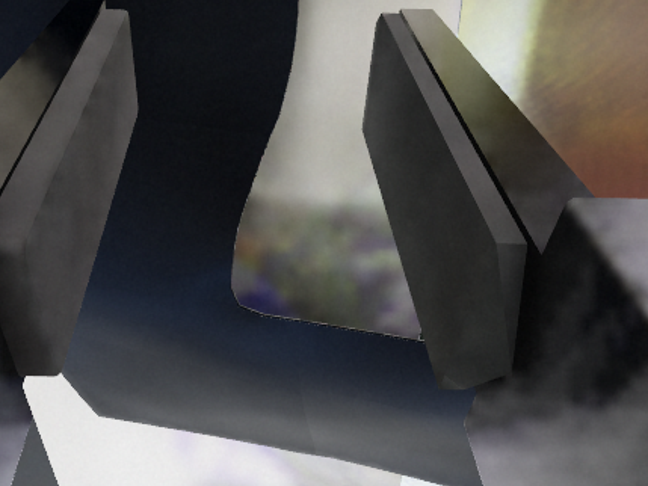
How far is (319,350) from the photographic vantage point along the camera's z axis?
0.121 meters

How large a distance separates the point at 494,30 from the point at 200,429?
14.6 cm

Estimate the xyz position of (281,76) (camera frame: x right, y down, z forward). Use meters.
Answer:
(-0.008, -0.032, 0.108)

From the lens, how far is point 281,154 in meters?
0.133

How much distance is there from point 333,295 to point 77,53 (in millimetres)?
112

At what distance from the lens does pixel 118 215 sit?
107mm

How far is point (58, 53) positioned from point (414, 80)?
3.5 centimetres

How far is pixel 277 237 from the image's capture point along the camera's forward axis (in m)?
0.148

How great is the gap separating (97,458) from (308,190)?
0.471 ft

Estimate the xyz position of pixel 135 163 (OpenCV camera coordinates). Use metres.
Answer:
(-0.036, -0.015, 0.105)

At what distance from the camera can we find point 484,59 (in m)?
0.117

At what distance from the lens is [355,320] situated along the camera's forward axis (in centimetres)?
16.3

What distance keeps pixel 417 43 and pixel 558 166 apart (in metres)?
0.024

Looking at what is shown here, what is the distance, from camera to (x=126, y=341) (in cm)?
13.6

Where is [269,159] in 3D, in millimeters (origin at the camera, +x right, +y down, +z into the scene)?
(-13, -20, 134)

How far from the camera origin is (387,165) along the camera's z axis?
0.214 ft

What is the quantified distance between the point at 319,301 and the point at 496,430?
0.377 ft

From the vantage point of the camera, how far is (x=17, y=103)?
0.046m
